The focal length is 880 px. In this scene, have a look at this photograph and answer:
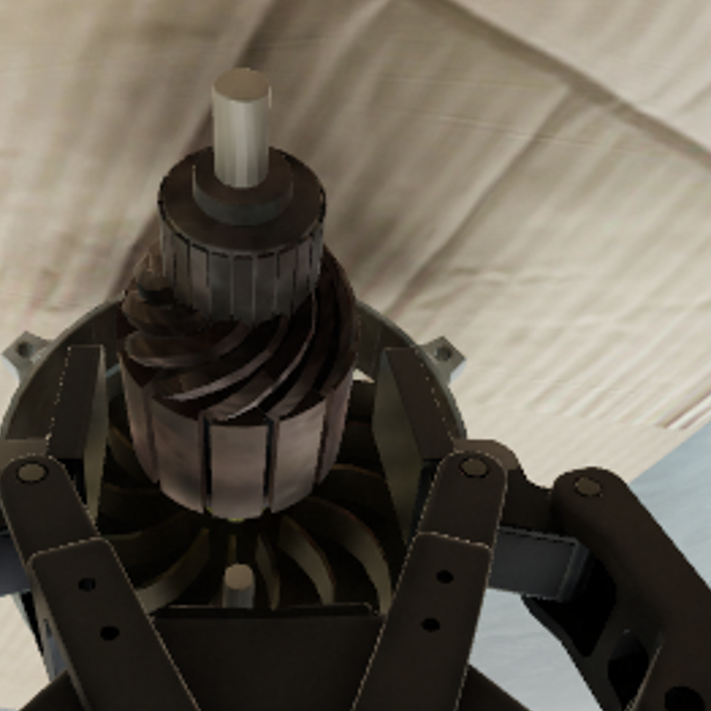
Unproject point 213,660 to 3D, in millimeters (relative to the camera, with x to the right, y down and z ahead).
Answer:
(-17, 40, 108)

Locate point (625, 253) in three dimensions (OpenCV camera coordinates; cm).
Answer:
(7.3, -2.6, 22.7)

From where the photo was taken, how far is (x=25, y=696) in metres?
0.51

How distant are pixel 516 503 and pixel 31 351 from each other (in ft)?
0.42

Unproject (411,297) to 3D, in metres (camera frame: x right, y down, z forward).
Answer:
(0.015, -0.015, 0.230)

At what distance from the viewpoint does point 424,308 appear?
9.23 inches

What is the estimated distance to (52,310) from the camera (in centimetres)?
21.8

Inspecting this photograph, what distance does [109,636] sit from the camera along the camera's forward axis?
10.4 centimetres

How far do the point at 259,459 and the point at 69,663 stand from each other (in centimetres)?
5.1

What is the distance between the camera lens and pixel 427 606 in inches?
4.40

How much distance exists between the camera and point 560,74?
0.585 ft

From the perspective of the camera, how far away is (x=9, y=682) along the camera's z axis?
18.97 inches

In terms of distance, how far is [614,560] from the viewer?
5.11 inches

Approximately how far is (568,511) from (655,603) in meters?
0.02

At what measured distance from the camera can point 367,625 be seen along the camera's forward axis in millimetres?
116
